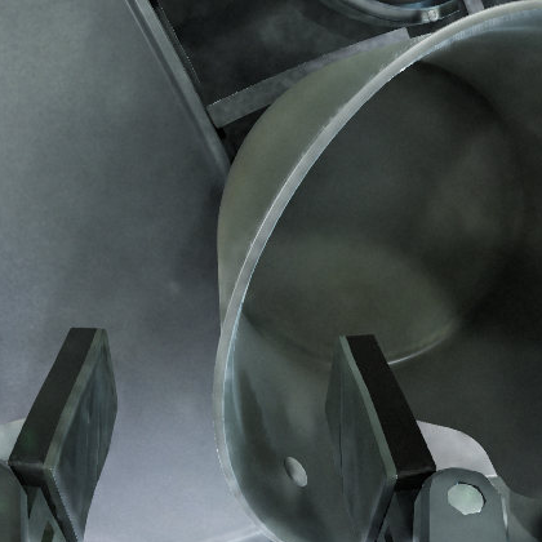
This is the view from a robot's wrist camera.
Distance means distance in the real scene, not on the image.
The distance of pixel (x=220, y=396) from pixel (x=478, y=298) is about 0.18 m.
The camera sees pixel (x=94, y=90) at a depth of 0.16 m.
Between pixel (x=94, y=90) and pixel (x=534, y=109), the distance is 0.17 m.
Between pixel (x=220, y=396) and pixel (x=478, y=298), the object deeper in the scene is pixel (x=478, y=298).
The distance from the camera to pixel (x=435, y=244) is 0.21 m.
For pixel (x=430, y=250) versus pixel (x=534, y=109), the deeper object is pixel (x=430, y=250).
Pixel (x=80, y=289) has a depth from the camera of 0.19 m.
The direct distance between pixel (x=435, y=244) and pixel (x=80, y=289) works out to 0.16 m.
